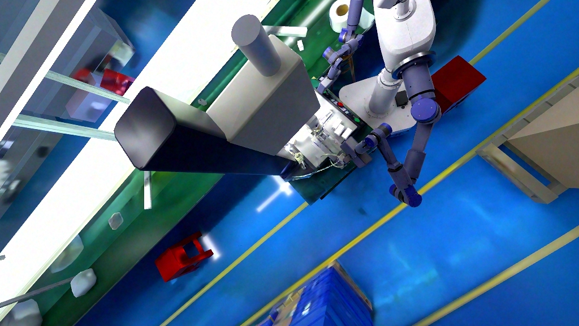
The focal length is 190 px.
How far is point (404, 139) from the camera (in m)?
1.966
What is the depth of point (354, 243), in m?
2.033
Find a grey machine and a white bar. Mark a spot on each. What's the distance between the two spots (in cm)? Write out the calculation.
Grey machine: at (243, 120), depth ≈ 54.3 cm
White bar: at (272, 29), depth ≈ 158.7 cm
Offset across the image ≈ 97.5 cm
Depth offset = 158.7 − 54.3 = 104.4 cm
Straight-line distance = √(offset across the image² + depth offset²) = √(97.5² + 104.4²) = 142.8 cm
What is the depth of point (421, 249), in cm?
185.4
